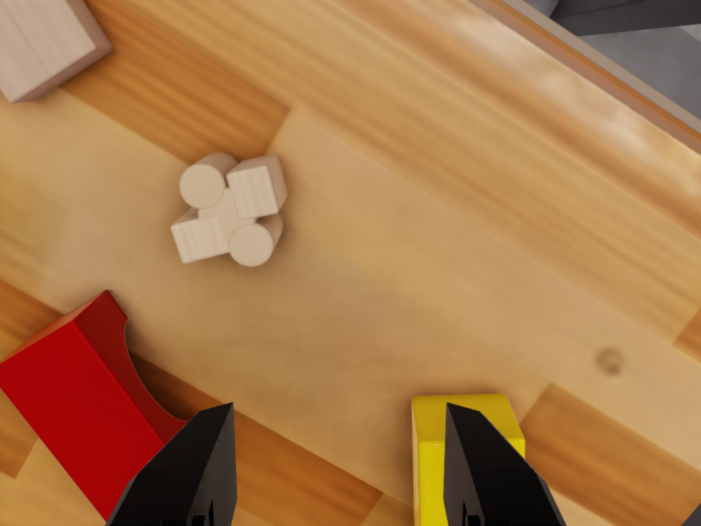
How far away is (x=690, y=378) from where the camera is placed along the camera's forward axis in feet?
0.754

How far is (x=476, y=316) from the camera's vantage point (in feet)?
0.741

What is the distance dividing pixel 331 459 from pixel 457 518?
0.092 m

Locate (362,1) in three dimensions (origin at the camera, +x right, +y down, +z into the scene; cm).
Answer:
(0.3, -7.1, 20.2)

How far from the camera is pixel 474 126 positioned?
0.211m

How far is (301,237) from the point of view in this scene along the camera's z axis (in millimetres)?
220

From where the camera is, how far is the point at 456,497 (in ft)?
0.509

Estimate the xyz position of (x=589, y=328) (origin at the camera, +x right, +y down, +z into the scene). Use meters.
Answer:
(0.073, 0.020, 0.226)

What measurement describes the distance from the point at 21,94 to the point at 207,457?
0.114 meters

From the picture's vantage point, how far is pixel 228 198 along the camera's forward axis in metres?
0.190

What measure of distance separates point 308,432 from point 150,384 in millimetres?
52

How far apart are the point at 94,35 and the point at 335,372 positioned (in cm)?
11.9

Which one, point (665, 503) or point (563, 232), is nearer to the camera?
point (563, 232)

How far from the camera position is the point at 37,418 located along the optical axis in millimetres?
205

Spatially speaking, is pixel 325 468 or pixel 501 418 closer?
pixel 501 418

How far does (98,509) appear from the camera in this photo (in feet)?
0.698
